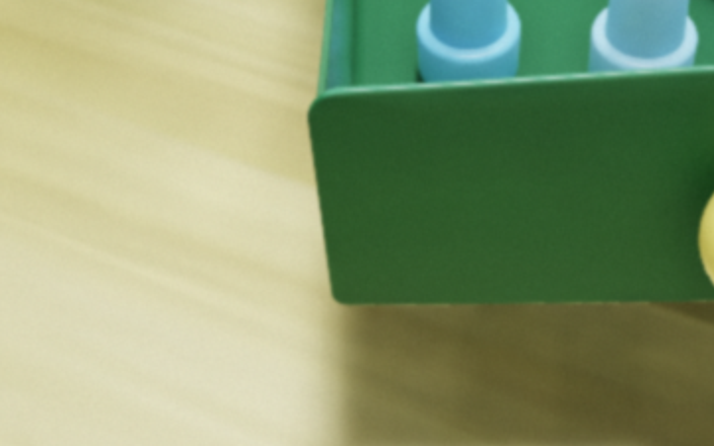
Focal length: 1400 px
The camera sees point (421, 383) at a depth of 41 cm.
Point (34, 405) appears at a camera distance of 41 cm.
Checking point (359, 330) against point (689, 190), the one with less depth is point (689, 190).
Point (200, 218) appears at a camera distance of 45 cm.
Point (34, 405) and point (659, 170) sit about 21 cm from each other.
